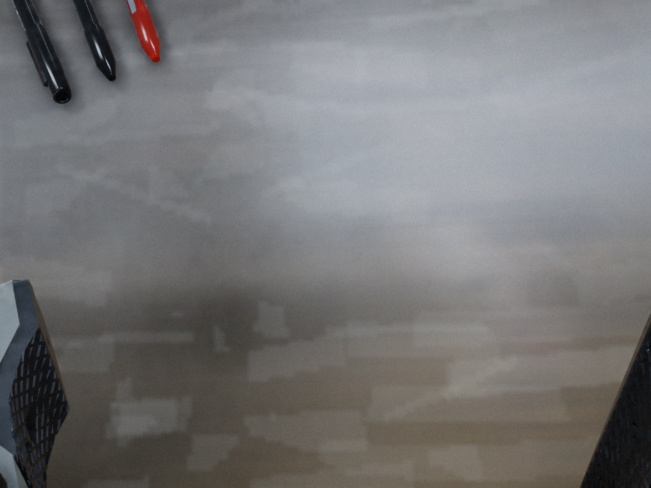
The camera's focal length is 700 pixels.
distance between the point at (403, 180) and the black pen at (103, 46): 17 centimeters
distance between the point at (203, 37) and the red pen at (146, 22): 3 centimeters
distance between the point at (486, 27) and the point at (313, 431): 23 centimeters
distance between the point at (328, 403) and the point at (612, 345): 12 centimeters
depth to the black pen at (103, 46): 36 centimeters
